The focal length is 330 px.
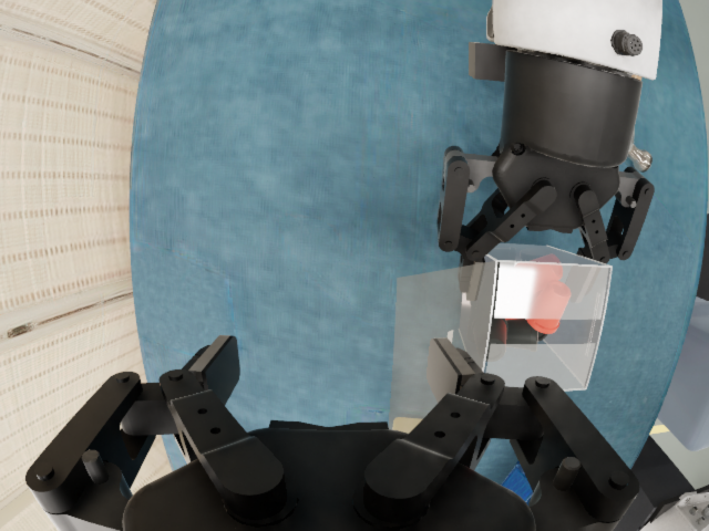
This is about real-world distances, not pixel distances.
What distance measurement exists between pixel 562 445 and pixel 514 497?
24mm

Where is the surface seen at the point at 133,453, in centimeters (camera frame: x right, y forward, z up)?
(-6.9, 7.5, -5.9)

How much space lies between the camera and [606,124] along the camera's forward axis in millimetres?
106

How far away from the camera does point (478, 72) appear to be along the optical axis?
178mm

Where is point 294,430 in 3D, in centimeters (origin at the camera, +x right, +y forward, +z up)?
(-1.5, 7.4, -4.1)

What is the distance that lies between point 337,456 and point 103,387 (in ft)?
0.249

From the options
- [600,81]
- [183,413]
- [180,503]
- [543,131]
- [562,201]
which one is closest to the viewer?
[180,503]

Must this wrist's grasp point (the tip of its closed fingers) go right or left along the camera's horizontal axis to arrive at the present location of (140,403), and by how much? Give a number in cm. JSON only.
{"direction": "left", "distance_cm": 5.8}

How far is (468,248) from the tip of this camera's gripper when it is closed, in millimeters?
105

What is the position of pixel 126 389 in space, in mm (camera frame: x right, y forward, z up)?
(-70, 79, -38)

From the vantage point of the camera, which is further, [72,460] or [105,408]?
[105,408]

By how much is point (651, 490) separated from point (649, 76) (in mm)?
701

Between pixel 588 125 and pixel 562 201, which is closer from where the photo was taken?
pixel 588 125

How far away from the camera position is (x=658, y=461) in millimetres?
392

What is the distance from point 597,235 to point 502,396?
13.5 centimetres

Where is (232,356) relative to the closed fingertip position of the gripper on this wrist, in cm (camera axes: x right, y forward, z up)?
(-4.2, -1.7, 0.1)

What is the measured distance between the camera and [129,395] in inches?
3.07

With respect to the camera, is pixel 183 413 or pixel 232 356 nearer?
pixel 183 413

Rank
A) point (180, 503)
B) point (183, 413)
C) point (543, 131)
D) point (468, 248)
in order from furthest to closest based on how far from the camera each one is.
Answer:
point (468, 248) → point (543, 131) → point (183, 413) → point (180, 503)

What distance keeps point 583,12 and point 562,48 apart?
1.9 centimetres

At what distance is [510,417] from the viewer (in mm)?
90

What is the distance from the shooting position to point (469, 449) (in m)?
0.075

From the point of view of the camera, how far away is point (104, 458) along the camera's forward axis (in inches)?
2.26

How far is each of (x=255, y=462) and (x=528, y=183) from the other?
0.176m

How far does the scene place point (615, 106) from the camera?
100mm

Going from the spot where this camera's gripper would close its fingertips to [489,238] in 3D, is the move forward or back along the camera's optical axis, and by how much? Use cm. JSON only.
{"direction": "forward", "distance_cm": 3.9}

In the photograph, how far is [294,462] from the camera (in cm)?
6.3
